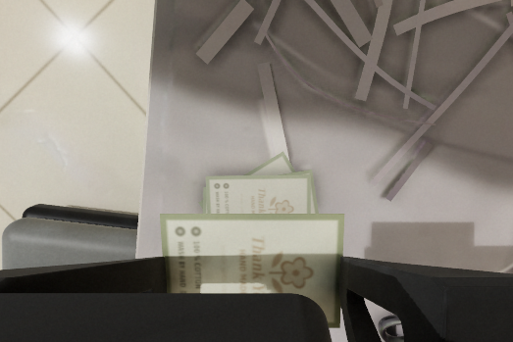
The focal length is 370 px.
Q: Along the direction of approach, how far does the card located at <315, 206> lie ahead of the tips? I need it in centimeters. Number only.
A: 9.9
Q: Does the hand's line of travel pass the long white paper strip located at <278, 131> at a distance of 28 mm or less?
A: no
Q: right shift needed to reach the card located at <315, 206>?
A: yes
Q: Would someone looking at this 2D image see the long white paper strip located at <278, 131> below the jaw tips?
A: no
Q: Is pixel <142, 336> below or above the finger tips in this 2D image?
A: below
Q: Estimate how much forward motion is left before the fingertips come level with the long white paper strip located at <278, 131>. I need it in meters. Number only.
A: 0.104
